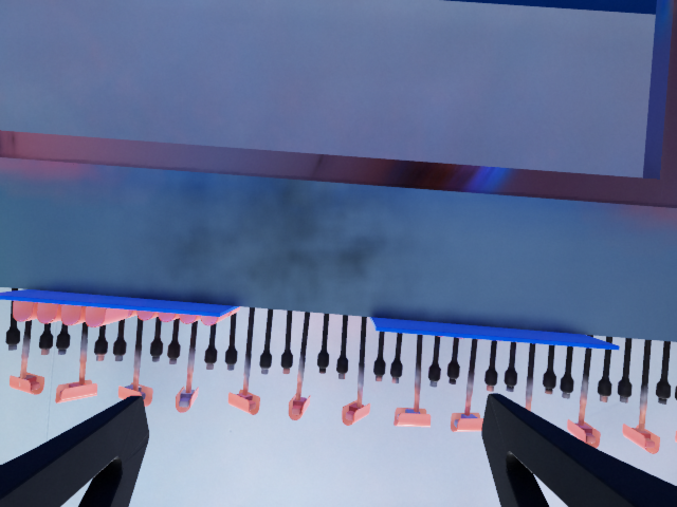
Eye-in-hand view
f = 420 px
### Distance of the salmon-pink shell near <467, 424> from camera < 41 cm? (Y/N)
N.

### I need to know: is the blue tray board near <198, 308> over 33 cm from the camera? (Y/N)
Y.

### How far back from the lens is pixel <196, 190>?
68.3 cm.

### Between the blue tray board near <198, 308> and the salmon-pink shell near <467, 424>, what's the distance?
59.6 cm.

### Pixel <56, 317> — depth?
62.2 cm.

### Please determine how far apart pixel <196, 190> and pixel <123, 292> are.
20.2 cm.

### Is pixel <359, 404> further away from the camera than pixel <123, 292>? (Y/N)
Y.

